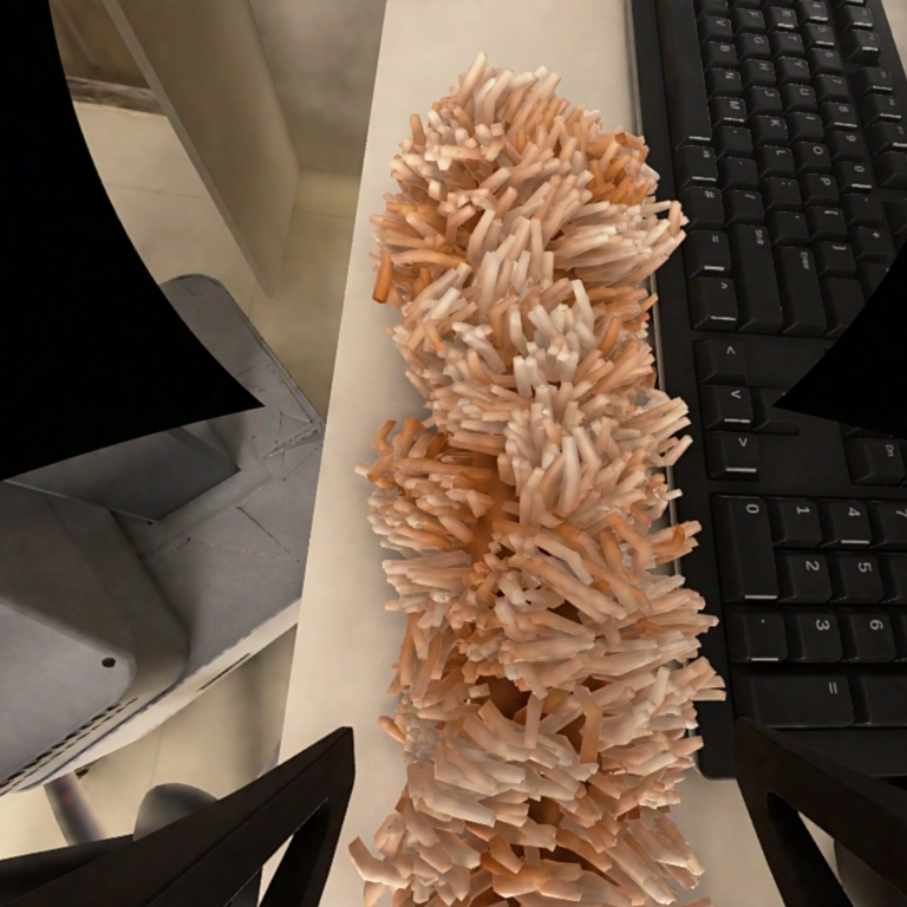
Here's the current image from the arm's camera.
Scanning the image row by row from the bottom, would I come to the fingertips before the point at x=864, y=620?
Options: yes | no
yes
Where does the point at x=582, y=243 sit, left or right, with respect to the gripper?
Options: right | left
right
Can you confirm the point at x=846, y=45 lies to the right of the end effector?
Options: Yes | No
Yes
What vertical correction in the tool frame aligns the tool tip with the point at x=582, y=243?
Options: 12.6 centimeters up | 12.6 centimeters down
12.6 centimeters up
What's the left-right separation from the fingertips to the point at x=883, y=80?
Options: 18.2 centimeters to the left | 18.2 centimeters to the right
18.2 centimeters to the right
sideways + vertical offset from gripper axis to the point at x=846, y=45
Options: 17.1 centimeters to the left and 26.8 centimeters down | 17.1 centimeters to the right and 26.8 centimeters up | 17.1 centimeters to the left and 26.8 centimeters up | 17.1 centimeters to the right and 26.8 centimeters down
17.1 centimeters to the right and 26.8 centimeters up
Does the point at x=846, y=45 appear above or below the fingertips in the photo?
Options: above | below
above
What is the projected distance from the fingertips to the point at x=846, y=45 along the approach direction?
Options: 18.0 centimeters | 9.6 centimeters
18.0 centimeters
